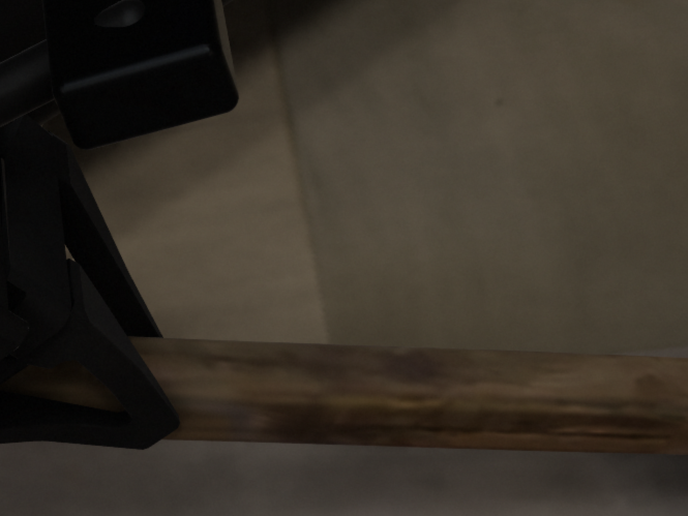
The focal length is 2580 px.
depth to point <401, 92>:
926 mm.
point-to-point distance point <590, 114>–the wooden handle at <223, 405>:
254 mm.
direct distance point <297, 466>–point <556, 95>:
194 mm.
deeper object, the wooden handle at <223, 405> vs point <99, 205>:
Point <99, 205>.
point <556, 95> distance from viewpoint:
924 mm.
